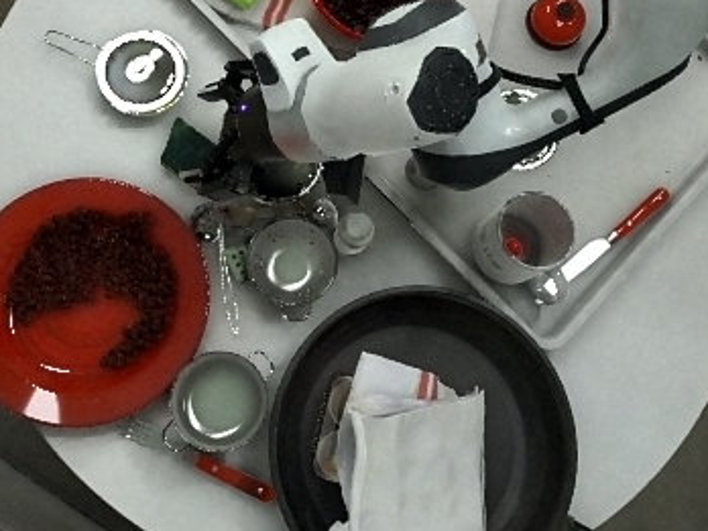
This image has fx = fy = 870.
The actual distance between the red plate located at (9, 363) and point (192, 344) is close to 18.4cm.
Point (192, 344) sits 90.9cm from the camera.
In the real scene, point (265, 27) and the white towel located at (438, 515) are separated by 55.8cm, point to point.
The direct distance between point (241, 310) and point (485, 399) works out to 27.9cm.
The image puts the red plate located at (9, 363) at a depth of 88.8cm.
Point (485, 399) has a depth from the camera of 96.5cm.
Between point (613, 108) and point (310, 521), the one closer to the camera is point (613, 108).
